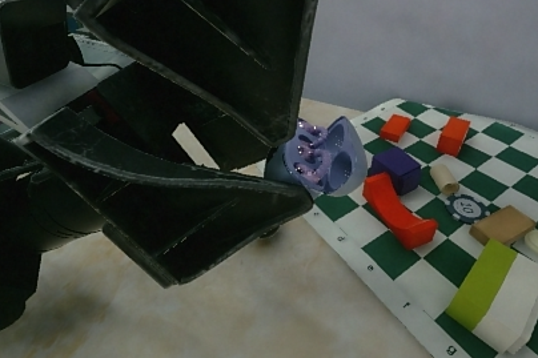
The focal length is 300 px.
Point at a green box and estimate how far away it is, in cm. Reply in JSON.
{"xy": [476, 300], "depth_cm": 20.7}
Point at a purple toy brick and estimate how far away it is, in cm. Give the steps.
Pixel: (385, 163)
Opposite edges: (375, 155), (417, 184)
Span in the image = √((417 − 375)² + (184 − 155)²) = 51 px
True span ≈ 5.3 cm
Distance from the camera = focal length × true span / span in the image = 300 × 5.3 / 51 = 31.2 cm
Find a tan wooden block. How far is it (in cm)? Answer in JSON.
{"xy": [513, 225], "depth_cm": 27.5}
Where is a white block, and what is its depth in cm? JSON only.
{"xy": [521, 314], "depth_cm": 19.8}
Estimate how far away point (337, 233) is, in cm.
29.4
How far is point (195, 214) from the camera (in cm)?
15.5
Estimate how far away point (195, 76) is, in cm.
9.9
